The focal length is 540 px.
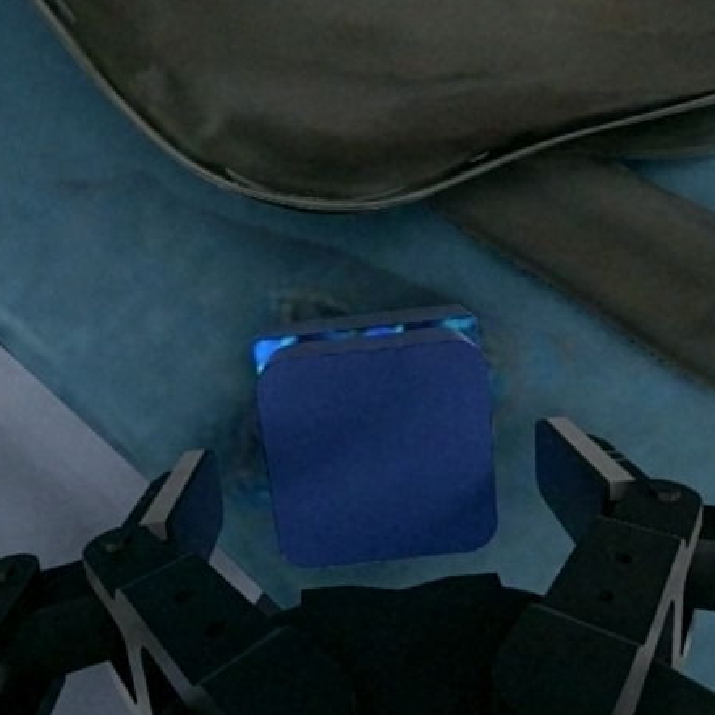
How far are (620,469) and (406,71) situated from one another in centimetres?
9.2

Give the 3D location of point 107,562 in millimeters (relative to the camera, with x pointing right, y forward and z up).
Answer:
(-44, 96, -35)

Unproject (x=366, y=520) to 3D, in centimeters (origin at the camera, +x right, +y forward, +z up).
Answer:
(0.2, 14.7, -4.3)

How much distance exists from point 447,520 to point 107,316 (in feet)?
0.398

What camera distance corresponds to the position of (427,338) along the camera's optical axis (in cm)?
14.0

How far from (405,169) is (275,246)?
0.213ft

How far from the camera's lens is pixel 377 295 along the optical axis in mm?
174

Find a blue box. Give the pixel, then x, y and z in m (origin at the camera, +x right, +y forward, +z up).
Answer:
(325,397), at (-0.008, 0.138, -0.010)

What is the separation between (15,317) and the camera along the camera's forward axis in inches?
6.75

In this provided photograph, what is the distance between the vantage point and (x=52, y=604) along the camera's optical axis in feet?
0.308

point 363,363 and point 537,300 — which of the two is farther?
point 537,300

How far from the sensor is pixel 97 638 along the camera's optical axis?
3.85 inches

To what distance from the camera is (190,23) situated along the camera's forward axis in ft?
0.330

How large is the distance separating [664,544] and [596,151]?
11.4cm

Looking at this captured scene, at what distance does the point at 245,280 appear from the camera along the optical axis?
17.1 cm

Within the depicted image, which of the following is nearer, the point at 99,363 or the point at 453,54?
the point at 453,54

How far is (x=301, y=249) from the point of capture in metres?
0.169

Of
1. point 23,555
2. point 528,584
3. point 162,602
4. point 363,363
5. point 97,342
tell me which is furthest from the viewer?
point 528,584
